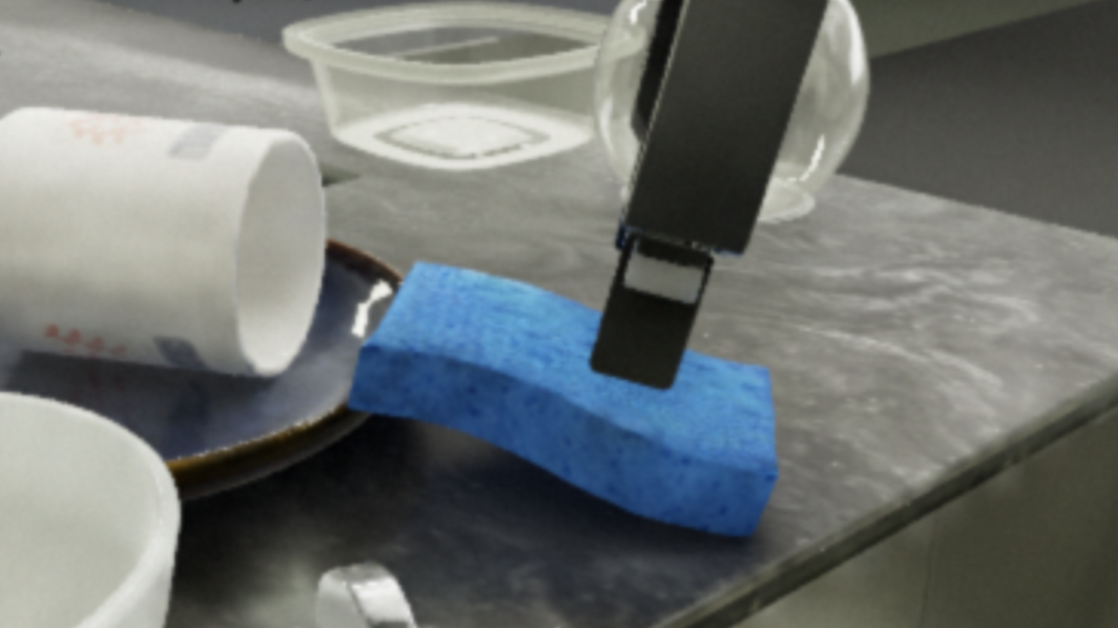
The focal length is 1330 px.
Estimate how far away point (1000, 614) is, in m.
0.448
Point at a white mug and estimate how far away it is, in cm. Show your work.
Pixel: (105, 209)
Endpoints: (128, 361), (152, 119)
Size in the image = √((152 - 128)² + (361 - 119)²) = 243 px
True size ≈ 7.7 cm
Depth = focal length × true size / size in the image = 1330 × 7.7 / 243 = 42.1 cm
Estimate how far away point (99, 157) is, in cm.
41.0
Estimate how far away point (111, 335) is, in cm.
42.0
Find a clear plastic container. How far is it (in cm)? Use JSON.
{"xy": [384, 62], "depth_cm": 65.5}
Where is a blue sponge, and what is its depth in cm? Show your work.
Pixel: (503, 390)
Endpoints: (380, 327), (777, 467)
Size in the image = √((777 - 380)² + (467 - 327)²) = 421 px
True size ≈ 11.2 cm
Depth = focal length × true size / size in the image = 1330 × 11.2 / 421 = 35.4 cm
